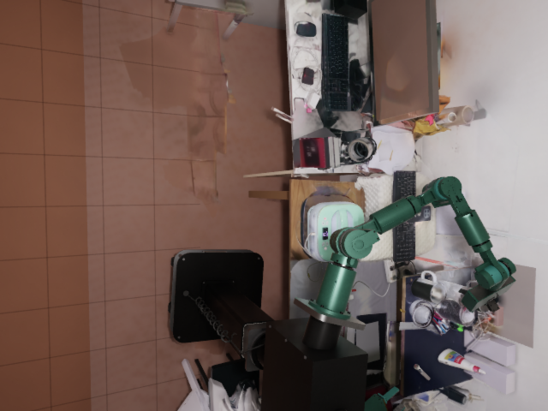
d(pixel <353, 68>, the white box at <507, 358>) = 4.7 feet
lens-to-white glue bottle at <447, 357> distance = 5.0 feet
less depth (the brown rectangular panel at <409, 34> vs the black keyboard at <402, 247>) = the brown rectangular panel
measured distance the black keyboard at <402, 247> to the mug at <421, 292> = 1.0 feet
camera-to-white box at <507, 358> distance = 4.8 feet
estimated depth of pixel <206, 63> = 7.2 feet
